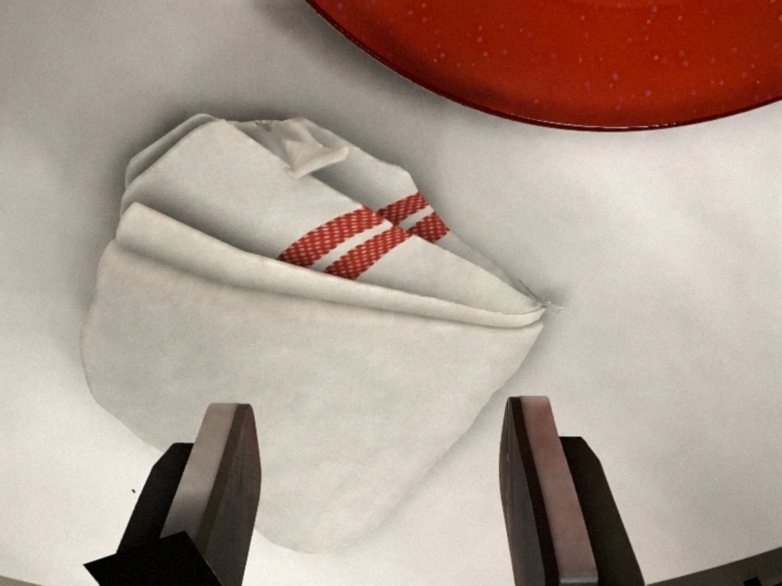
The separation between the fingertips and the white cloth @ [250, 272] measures 12 centimetres.
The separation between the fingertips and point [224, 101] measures 16 centimetres.
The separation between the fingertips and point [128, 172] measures 15 centimetres.
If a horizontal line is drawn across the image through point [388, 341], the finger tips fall below it.
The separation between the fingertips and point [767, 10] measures 17 centimetres.
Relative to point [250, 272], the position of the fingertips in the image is lower.
